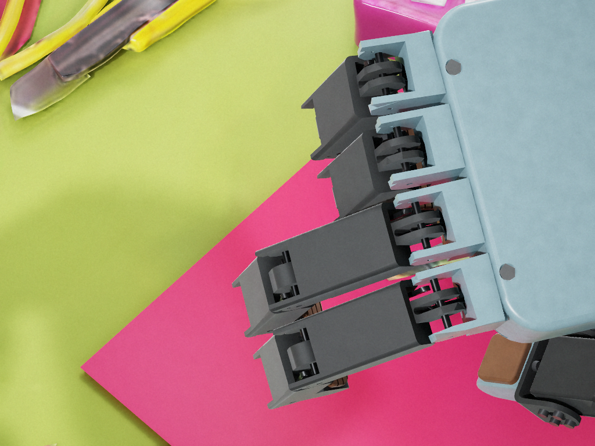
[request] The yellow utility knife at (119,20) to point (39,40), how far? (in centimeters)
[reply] 3.9 cm
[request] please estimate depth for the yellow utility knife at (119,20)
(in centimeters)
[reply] 80.9 cm
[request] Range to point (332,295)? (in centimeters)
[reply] 55.4 cm
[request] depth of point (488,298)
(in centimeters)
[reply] 51.9 cm
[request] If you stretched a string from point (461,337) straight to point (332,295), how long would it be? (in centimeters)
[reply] 18.3 cm
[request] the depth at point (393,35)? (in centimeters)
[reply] 79.6 cm
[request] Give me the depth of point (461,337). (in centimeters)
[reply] 72.5 cm
